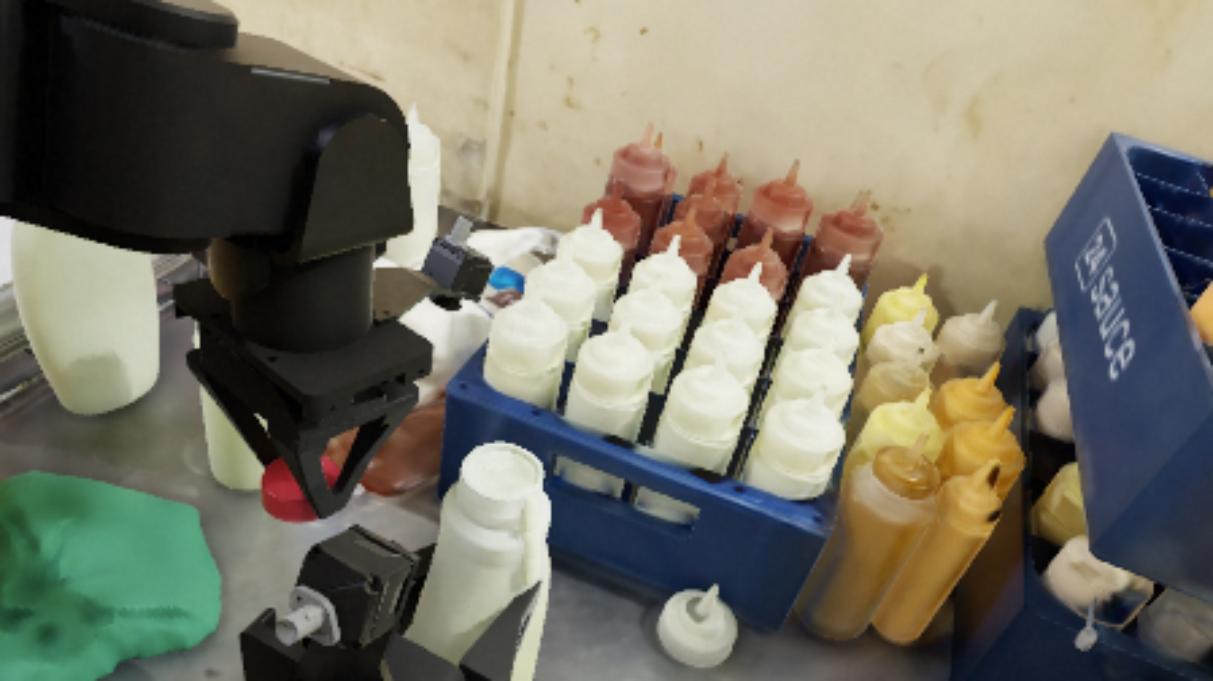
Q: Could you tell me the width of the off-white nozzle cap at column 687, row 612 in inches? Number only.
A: 2.2
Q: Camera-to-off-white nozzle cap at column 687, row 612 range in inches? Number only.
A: 22.9
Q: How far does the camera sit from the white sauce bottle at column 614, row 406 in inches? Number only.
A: 22.8
